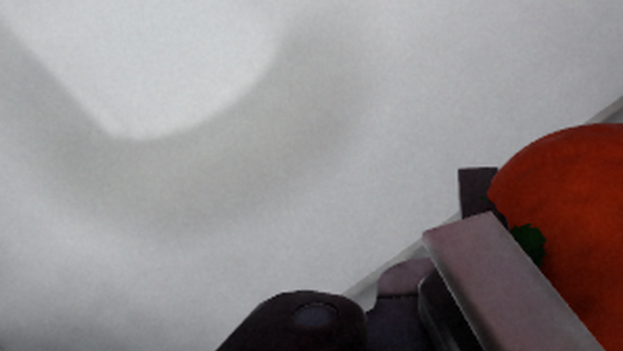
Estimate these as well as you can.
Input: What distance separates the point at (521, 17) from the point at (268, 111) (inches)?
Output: 4.1in.
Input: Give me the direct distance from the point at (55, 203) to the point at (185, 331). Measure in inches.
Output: 3.0in.
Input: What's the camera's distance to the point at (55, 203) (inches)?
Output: 16.2in.
